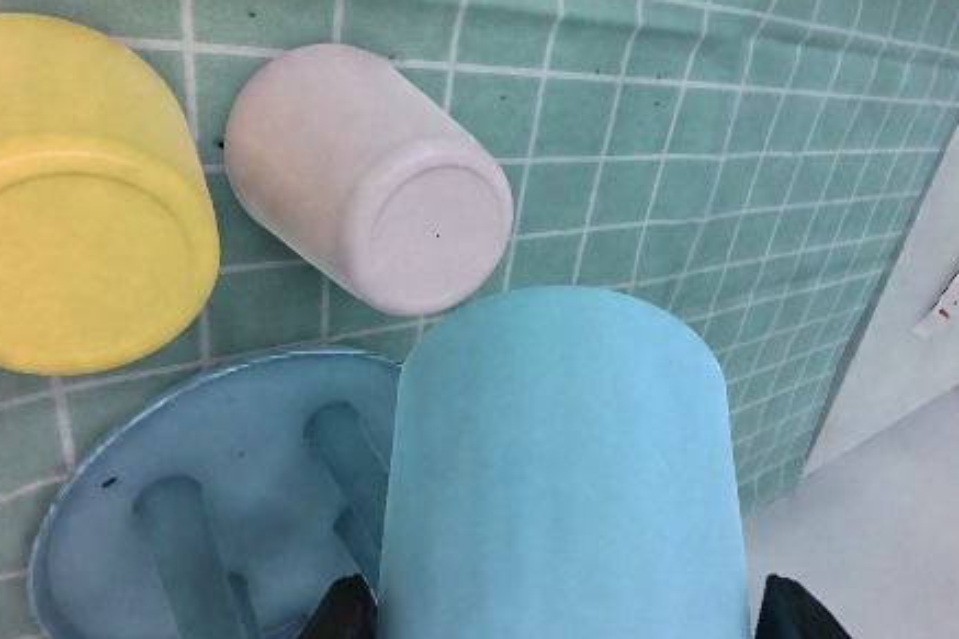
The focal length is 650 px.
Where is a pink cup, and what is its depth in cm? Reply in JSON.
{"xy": [411, 229], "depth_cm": 18.3}
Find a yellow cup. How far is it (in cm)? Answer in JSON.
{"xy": [29, 172], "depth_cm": 12.5}
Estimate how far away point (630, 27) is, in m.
0.298
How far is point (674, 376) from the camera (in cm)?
12.2
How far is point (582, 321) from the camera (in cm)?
12.4
